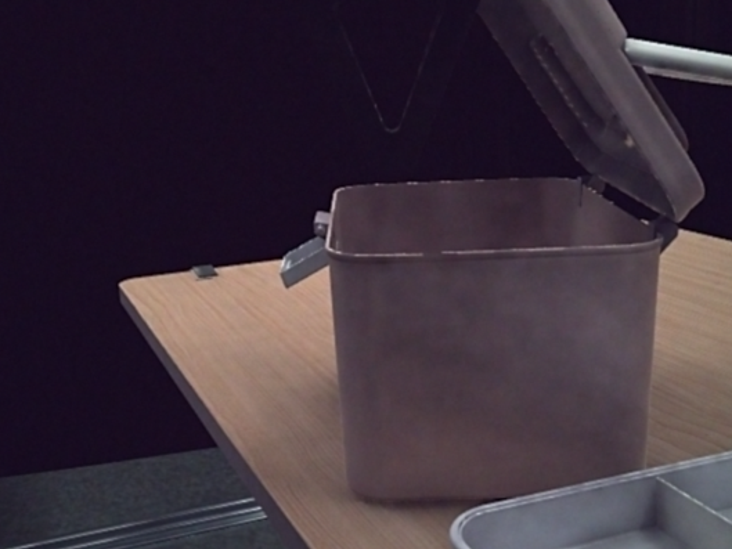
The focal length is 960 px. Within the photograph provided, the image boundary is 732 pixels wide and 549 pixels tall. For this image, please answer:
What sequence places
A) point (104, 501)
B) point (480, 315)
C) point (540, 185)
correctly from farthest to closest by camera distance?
1. point (104, 501)
2. point (540, 185)
3. point (480, 315)

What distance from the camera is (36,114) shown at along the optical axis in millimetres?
1883

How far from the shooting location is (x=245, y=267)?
963 mm

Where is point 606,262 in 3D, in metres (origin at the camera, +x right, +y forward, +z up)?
(0.107, 0.431, 0.006)

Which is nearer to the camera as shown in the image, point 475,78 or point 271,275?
point 271,275

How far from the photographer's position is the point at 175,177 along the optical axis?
6.545 ft

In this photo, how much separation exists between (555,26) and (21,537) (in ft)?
4.931

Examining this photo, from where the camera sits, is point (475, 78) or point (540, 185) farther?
point (475, 78)

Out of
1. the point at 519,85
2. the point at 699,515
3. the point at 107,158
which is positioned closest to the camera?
the point at 699,515

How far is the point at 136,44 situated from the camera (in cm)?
193.6

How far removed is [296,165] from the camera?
203.3 centimetres

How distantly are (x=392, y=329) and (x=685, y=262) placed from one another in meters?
0.560

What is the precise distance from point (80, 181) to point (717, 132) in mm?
1371

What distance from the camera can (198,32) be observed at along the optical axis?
77.82 inches

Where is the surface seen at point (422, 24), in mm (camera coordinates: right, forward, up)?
(121, 2046, 533)

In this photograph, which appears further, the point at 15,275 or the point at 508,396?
the point at 15,275

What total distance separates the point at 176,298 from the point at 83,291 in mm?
1176

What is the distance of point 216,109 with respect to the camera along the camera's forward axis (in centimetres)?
200.9

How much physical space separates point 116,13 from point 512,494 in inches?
66.71

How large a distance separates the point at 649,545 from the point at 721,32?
6.164 feet

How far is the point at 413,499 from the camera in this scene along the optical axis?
1.514ft

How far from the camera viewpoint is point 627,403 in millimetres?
450

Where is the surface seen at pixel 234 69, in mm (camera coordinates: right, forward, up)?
(-275, 2000, 428)
